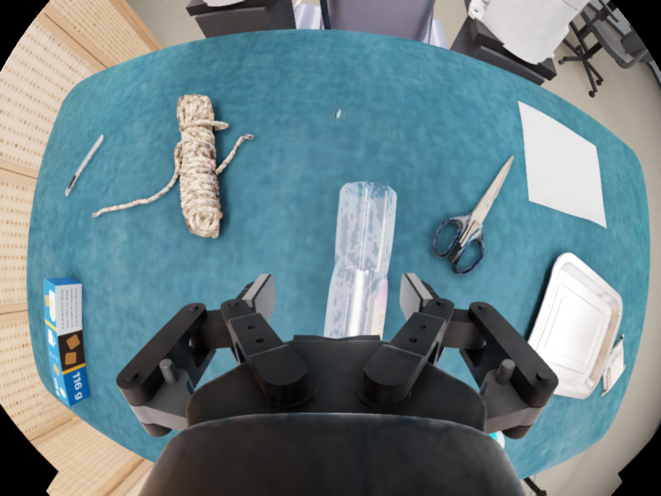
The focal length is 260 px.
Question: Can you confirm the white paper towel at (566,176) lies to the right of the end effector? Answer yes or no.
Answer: yes

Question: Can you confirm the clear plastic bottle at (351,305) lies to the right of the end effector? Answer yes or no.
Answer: yes

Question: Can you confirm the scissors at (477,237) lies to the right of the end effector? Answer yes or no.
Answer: yes

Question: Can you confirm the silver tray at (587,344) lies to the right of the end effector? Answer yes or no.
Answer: yes

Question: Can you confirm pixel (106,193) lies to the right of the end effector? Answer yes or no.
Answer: no

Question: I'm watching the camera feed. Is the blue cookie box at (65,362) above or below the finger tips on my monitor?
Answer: below

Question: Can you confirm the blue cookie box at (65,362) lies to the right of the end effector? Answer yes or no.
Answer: no

